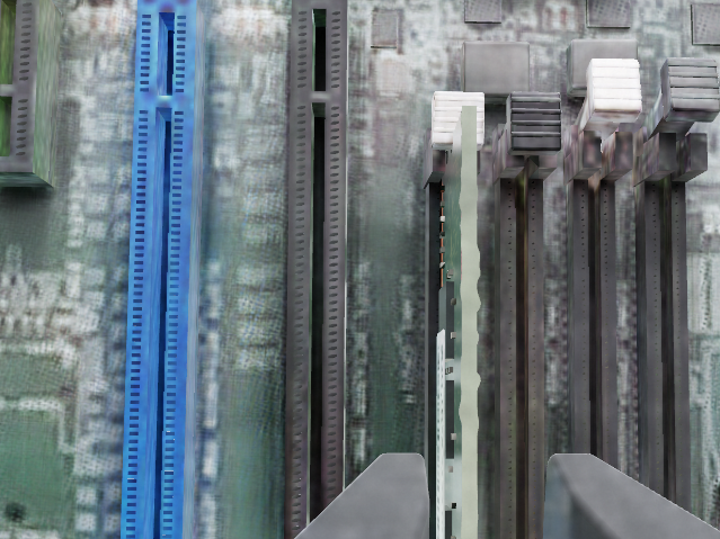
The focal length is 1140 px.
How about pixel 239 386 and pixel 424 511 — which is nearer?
pixel 424 511

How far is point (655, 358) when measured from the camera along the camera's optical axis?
0.505ft

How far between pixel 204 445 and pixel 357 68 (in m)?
0.057

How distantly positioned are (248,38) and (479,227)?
0.042 meters

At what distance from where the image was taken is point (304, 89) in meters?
0.152

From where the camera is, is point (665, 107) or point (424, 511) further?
point (665, 107)

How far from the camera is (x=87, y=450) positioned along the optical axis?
0.156m

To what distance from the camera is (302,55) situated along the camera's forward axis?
15.2 cm

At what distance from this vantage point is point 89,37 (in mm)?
163

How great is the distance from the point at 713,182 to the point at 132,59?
0.085 m

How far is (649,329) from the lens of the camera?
0.154 m

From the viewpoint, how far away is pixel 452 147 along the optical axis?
0.143 m

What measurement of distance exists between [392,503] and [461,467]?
0.036m

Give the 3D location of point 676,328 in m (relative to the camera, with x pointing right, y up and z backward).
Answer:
(0.044, -0.008, -0.154)

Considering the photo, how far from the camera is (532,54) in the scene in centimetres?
16.3

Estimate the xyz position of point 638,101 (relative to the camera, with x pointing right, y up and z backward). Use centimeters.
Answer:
(3.5, 2.1, -14.3)

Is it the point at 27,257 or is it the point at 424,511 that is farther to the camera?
the point at 27,257

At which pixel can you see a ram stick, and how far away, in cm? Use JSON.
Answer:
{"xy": [463, 320], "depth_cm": 12.6}
